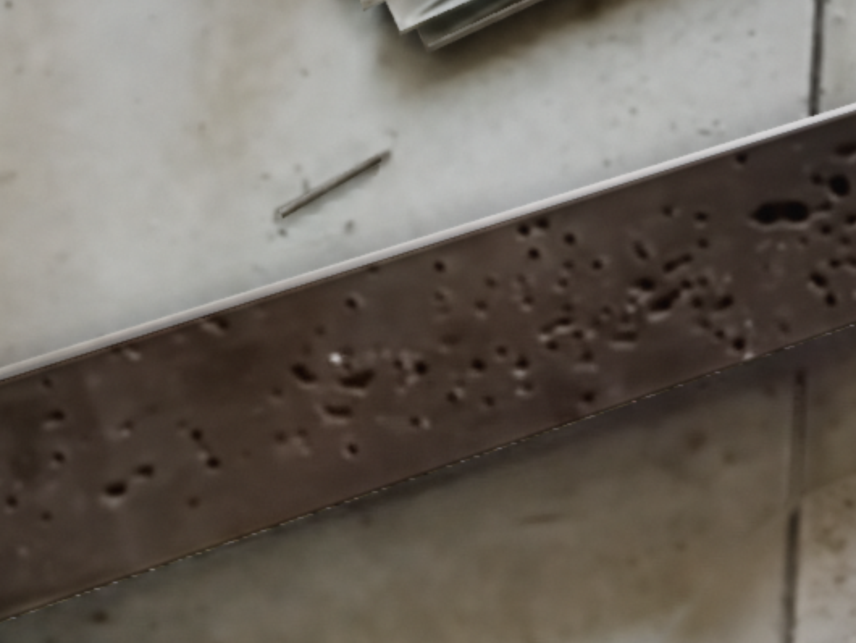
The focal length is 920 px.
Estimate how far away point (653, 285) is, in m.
0.239
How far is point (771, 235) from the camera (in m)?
0.238
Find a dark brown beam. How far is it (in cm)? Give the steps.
Position in the image: (2, 475)
Opposite edges: (400, 244), (474, 457)
Apparent span = √((474 - 400)² + (457 - 244)²) = 225 px
Actual span ≈ 6.0 cm
Depth = focal length × actual span / apparent span = 920 × 6.0 / 225 = 24.5 cm
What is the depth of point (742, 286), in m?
0.239
